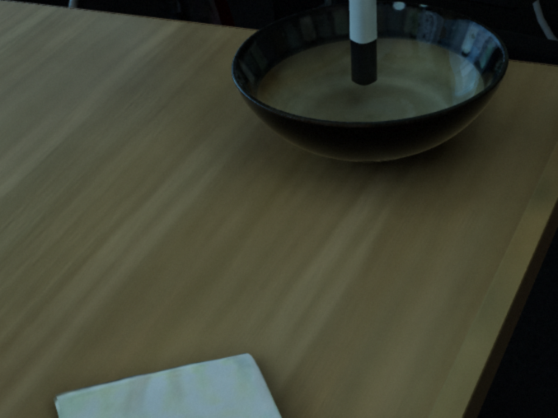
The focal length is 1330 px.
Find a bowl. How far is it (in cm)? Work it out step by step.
Pixel: (301, 76)
Opposite edges: (233, 81), (501, 81)
Apparent size = 501 - 233 = 268 px
True size: about 19.2 cm
Depth = focal length * true size / apparent size = 1330 * 19.2 / 268 = 95.3 cm
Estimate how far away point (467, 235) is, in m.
0.88
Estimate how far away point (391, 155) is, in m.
0.93
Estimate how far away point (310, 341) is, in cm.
79.4
